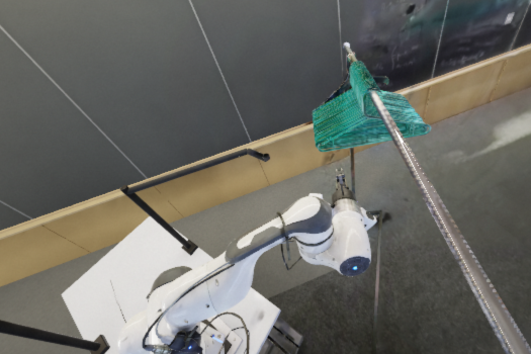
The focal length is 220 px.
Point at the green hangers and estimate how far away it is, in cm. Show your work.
Location: (333, 120)
Edge pixels: (315, 141), (370, 75)
Apparent size = sqrt((370 - 315)^2 + (141 - 75)^2) = 86 px
Real size ≈ 31.4 cm
Distance from the camera = focal length * real size / apparent size = 220 * 31.4 / 86 = 80.3 cm
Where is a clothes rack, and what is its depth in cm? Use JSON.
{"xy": [499, 320], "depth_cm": 26.0}
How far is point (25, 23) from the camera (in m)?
1.276
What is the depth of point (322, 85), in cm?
207.2
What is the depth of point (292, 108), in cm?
212.5
